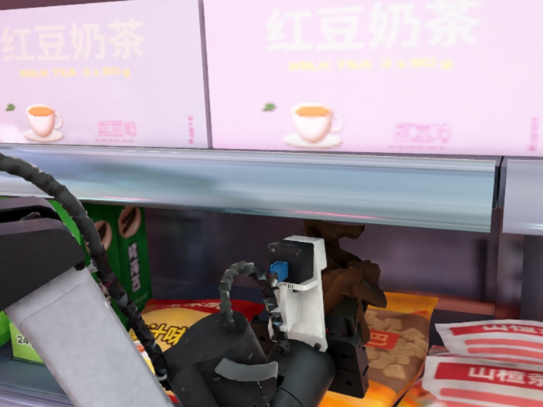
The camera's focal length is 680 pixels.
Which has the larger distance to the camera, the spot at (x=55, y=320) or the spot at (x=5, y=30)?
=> the spot at (x=5, y=30)
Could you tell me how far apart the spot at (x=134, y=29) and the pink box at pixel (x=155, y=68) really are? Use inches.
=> Looks like 1.6 inches.
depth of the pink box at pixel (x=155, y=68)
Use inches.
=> Maybe 24.5 inches.
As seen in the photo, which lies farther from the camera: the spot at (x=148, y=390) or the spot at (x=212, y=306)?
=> The more distant is the spot at (x=212, y=306).
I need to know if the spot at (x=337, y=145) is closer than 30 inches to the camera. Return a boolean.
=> True
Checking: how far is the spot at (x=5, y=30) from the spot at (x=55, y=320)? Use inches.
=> Estimated: 15.3 inches.
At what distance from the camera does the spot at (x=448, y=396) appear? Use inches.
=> I'd estimate 24.5 inches.
